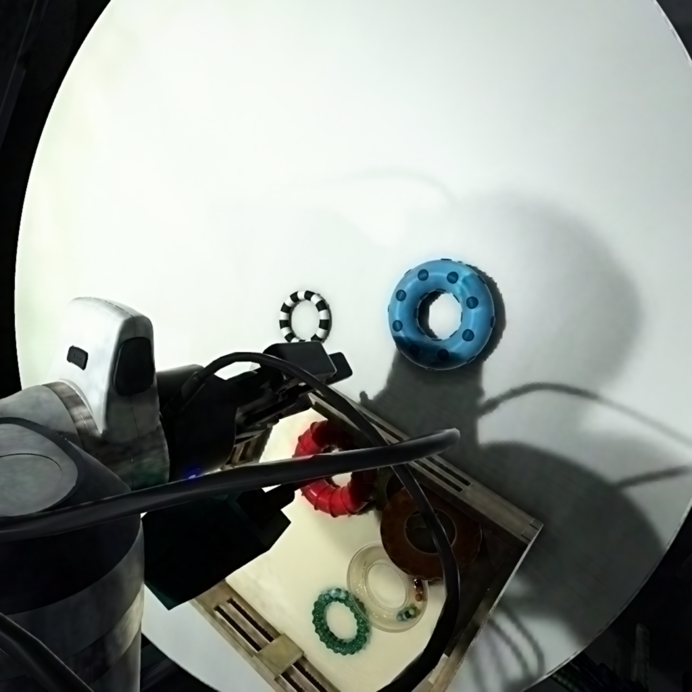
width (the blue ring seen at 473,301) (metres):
0.094
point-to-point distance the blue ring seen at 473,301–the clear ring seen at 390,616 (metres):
0.303
